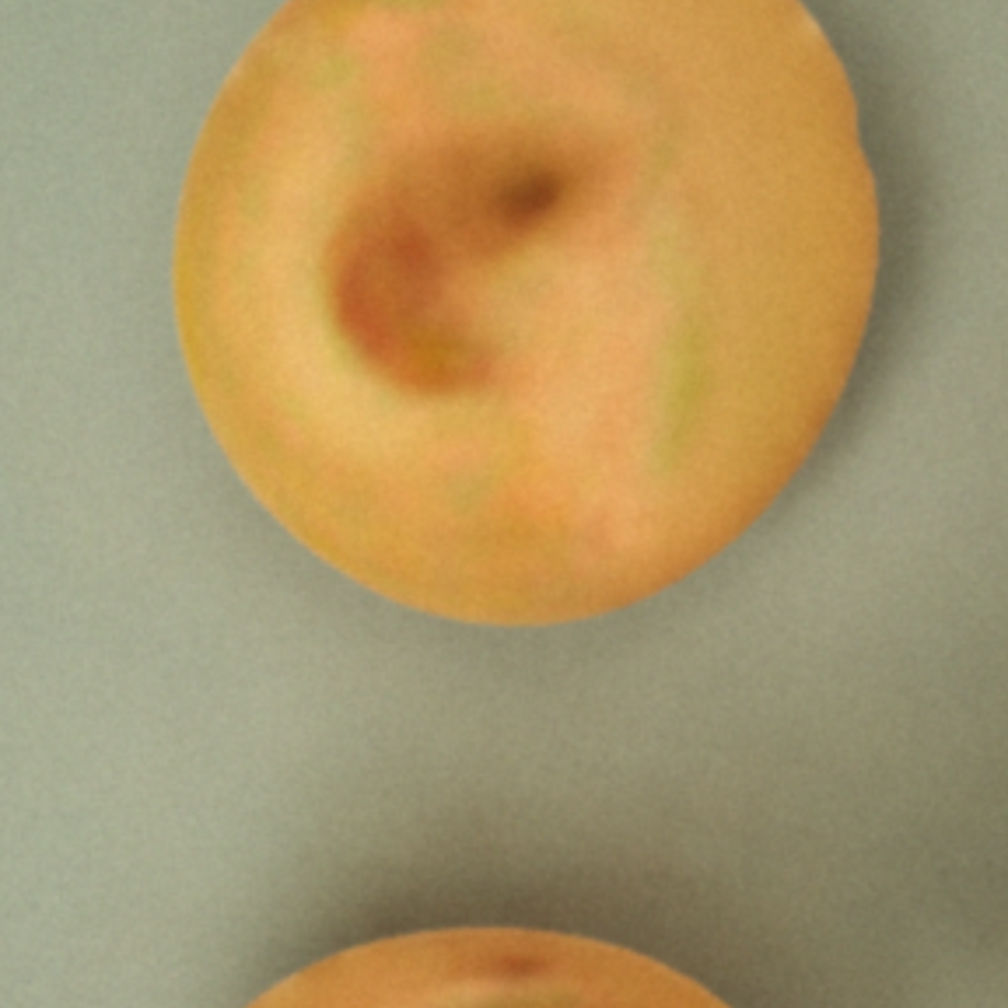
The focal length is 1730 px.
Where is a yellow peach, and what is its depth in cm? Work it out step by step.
Position in the image: (586, 260)
Edges: (175, 308), (871, 308)
Span in the image = 871 - 175 = 696 px
Physical span ≈ 8.6 cm
Depth = focal length × physical span / span in the image = 1730 × 8.6 / 696 = 21.4 cm
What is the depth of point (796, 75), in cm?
20.4
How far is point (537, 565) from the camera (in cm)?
21.2
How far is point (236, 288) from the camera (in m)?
0.21
